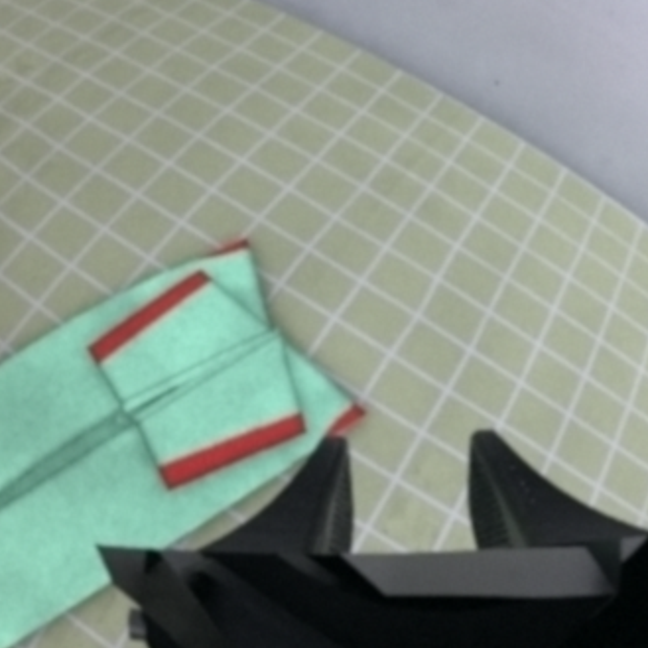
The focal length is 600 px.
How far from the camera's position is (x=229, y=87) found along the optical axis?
1.687 feet

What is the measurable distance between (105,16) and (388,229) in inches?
15.07

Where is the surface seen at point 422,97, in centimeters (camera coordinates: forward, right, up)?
(54.4, 9.1, 22.1)

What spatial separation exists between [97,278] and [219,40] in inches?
11.08

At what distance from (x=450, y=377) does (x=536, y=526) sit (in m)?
0.342

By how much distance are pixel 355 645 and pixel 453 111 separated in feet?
1.909

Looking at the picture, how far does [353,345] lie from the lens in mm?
423

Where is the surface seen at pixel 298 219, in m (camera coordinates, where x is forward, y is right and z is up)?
(0.462, -0.021, 0.082)

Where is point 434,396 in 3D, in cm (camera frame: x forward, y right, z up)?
(41.4, 7.8, -5.2)

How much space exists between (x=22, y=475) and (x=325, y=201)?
0.996 feet

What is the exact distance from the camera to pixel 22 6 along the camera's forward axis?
0.539 meters

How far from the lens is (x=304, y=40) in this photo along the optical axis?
55.7 centimetres

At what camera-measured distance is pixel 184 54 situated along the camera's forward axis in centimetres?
52.7

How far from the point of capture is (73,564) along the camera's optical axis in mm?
325

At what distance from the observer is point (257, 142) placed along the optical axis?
0.490 m

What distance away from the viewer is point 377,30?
20.88 inches

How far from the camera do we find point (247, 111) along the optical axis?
504 mm
